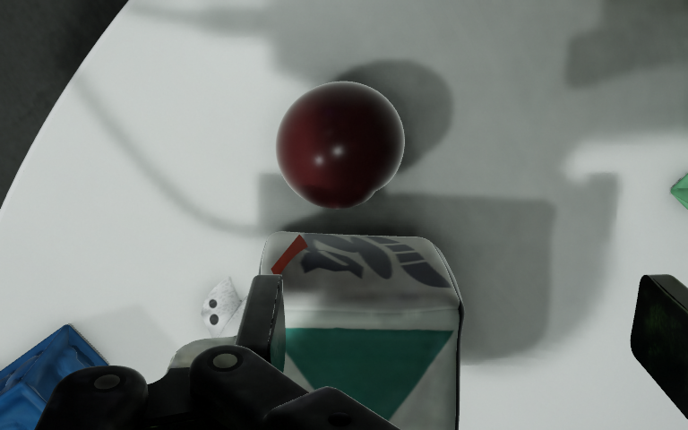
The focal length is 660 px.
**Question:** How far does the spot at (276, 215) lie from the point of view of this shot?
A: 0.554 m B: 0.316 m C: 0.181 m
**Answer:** B

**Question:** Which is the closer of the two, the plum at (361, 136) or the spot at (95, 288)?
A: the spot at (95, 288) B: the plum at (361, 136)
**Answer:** B

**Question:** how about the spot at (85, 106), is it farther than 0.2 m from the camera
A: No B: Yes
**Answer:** B

